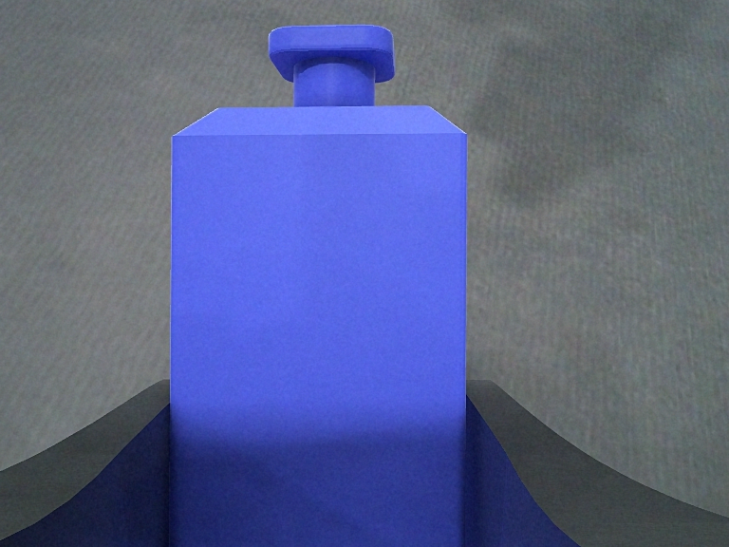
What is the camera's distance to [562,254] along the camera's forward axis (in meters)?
0.322

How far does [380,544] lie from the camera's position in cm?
10.8

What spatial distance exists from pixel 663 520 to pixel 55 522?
0.200 feet

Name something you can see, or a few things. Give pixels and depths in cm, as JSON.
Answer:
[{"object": "blue bottle shaped block", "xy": [369, 387], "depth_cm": 10.8}]

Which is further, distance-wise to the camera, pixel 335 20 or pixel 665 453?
pixel 335 20

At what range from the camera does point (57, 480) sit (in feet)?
0.273

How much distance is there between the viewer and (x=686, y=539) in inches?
2.47

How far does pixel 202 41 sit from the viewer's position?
14.97 inches

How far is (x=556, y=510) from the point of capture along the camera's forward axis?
7.3 centimetres

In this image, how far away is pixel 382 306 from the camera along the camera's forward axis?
108 millimetres

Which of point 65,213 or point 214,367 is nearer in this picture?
point 214,367

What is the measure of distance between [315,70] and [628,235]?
0.249m

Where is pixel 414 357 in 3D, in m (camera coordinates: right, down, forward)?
(0.007, 0.013, 0.108)

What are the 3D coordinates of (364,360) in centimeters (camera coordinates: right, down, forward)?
(0.0, 1.3, 10.8)

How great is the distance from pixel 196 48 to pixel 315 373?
1.014ft

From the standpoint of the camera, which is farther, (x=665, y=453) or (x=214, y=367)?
(x=665, y=453)

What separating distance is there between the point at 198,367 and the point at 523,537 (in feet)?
0.178

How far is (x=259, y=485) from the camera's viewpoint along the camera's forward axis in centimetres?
10.9
